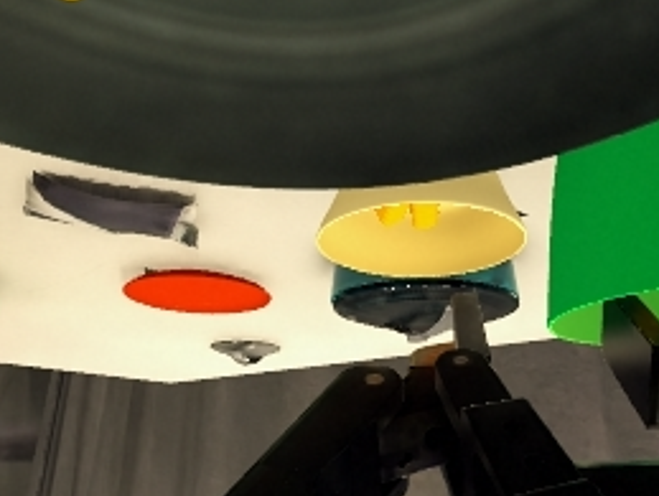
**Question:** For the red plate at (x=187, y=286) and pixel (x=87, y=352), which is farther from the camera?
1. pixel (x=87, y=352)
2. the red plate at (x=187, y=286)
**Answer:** 1.

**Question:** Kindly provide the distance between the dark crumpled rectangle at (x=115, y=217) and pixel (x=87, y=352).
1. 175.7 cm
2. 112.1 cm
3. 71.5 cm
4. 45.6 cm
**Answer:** 4.

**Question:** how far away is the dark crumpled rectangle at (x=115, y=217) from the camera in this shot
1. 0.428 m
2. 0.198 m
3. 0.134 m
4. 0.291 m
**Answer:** 4.

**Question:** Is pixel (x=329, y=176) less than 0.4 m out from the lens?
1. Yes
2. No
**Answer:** 1.

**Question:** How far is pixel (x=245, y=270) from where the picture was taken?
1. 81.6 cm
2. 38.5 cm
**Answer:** 2.

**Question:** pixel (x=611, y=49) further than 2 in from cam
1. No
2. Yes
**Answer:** 2.

